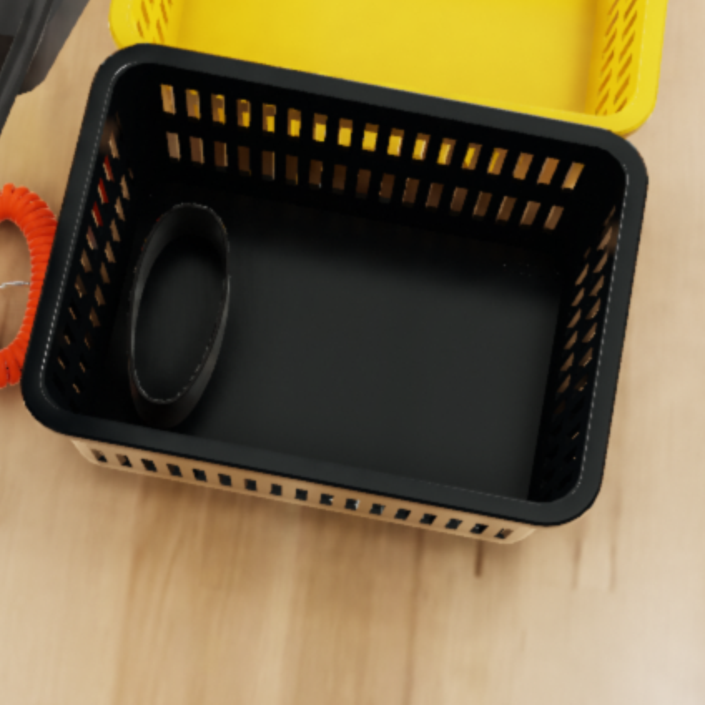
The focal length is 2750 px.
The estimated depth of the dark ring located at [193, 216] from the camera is 31 in.
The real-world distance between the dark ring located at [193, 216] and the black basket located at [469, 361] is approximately 3 in.
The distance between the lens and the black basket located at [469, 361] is 31 in.
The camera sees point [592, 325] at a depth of 29 in.
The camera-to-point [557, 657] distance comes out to 30 in.
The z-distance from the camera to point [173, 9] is 32 in.
